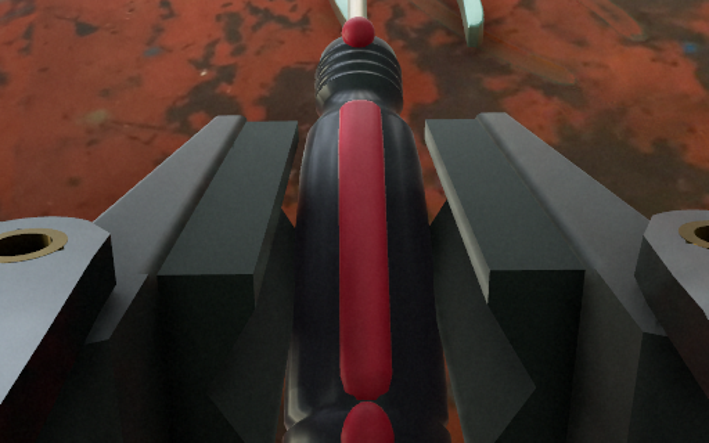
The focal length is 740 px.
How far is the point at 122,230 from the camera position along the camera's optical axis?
6.4 cm

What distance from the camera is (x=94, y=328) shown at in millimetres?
47

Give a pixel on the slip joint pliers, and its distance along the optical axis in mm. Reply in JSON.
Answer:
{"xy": [474, 8], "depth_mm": 247}

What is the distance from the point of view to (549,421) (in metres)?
0.063

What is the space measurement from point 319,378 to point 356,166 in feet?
0.106

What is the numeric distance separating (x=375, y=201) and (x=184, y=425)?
1.85 inches

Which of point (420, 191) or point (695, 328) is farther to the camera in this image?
point (420, 191)

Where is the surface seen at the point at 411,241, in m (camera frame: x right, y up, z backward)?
(0.008, -0.003, -0.101)

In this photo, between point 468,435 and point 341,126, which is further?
point 341,126

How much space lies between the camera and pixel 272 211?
72 millimetres

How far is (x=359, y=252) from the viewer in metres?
0.095

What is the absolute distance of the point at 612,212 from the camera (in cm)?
6.7

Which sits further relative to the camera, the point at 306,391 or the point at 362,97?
the point at 362,97

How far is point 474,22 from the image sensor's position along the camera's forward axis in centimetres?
24.3

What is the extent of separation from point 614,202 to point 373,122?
0.049m

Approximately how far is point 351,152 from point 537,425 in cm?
5.4

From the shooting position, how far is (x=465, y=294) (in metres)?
0.086

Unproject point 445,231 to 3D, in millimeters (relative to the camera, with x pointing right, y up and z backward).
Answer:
(13, -1, -105)
